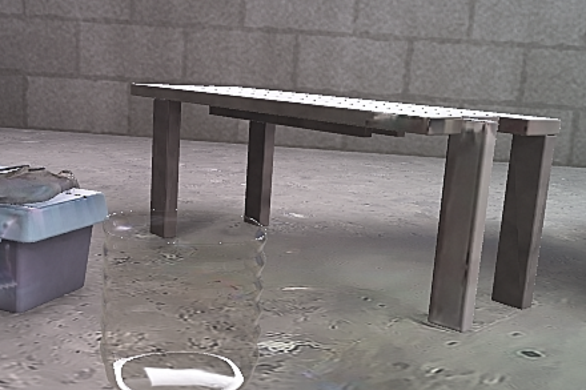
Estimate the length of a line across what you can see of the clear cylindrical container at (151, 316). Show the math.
True size ≈ 14.3 cm
Edge pixels: (101, 304), (262, 307)
Size in pixels = sqrt((262 - 101)^2 + (307 - 304)^2) = 161 px
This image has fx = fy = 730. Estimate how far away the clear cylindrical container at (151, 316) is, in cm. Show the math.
Distance from the camera = focal length * true size / size in pixels = 730 * 14.3 / 161 = 64.8 cm
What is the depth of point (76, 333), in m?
0.795
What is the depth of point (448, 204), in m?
0.862
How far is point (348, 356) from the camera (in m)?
0.779
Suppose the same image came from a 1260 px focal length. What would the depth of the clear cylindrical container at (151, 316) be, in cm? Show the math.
Distance from the camera = focal length * true size / size in pixels = 1260 * 14.3 / 161 = 111.9 cm
